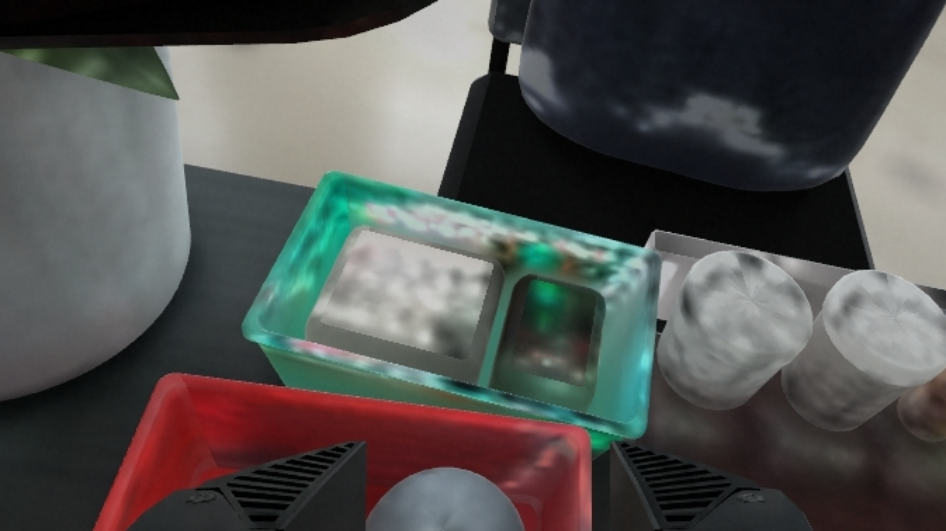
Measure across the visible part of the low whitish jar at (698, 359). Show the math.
Real size ≈ 4.4 cm
Opposite edges: (660, 334), (751, 395)
Apparent size = √((751 - 660)² + (395 - 334)²) = 110 px
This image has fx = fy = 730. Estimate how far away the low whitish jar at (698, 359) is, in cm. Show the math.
Distance = focal length × real size / apparent size = 730 × 4.4 / 110 = 29.2 cm
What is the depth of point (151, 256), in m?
0.28
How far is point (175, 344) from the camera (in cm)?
31.2
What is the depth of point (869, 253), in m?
0.80
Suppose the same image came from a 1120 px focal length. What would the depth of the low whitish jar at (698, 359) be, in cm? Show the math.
Distance = focal length × real size / apparent size = 1120 × 4.4 / 110 = 44.8 cm
